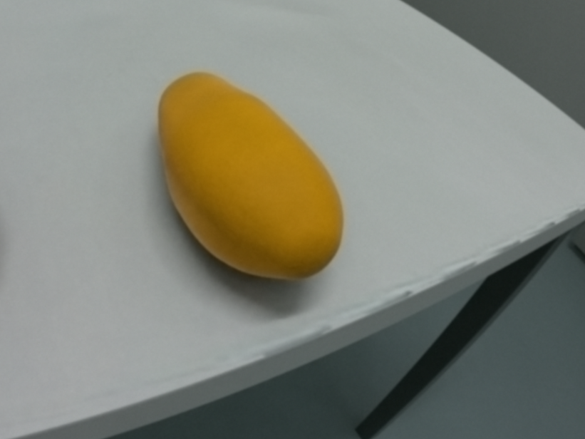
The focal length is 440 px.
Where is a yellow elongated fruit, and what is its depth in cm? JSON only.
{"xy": [224, 151], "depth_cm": 14.4}
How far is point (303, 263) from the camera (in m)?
0.14
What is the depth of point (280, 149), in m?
0.15
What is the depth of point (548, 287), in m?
1.41
